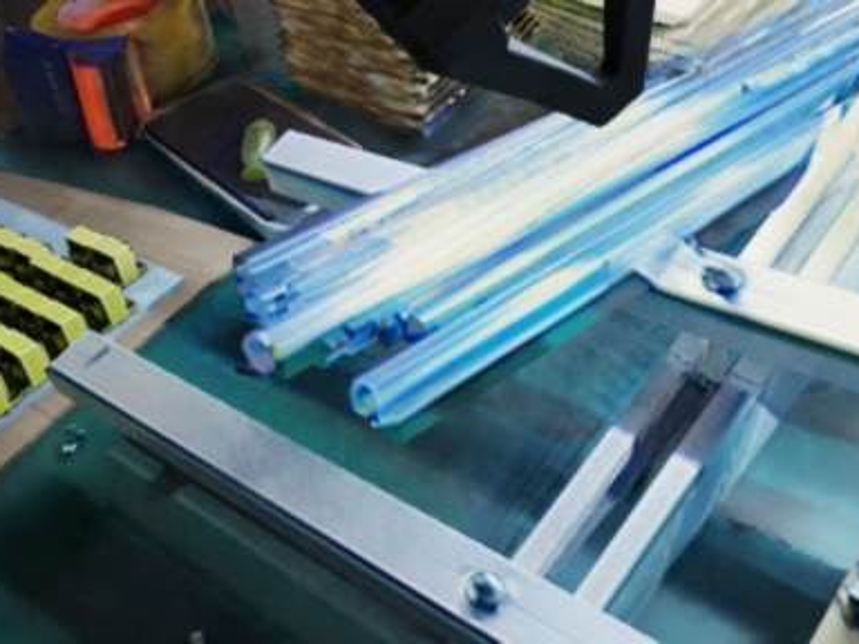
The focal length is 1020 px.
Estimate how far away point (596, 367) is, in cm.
41.5
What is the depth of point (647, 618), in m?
0.325
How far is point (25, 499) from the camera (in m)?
0.422
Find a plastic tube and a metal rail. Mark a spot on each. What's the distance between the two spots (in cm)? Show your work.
Plastic tube: at (553, 280), depth ≈ 30.3 cm
Metal rail: at (394, 555), depth ≈ 29.5 cm
Offset in the image plane ≈ 9.3 cm
Depth offset = 30.3 - 29.5 = 0.8 cm
Distance = √(offset in the image plane² + depth offset²) = √(9.3² + 0.8²) = 9.3 cm
